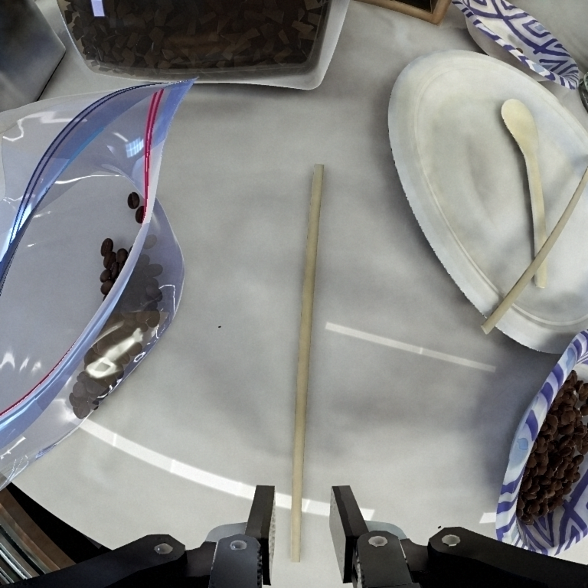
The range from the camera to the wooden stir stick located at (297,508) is 0.128 m.
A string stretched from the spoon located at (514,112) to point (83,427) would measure 0.362 m.
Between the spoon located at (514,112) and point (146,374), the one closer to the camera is point (146,374).
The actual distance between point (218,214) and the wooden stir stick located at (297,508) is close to 0.158 m.
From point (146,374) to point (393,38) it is 0.296 m.
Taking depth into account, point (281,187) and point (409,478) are 0.170 m apart.
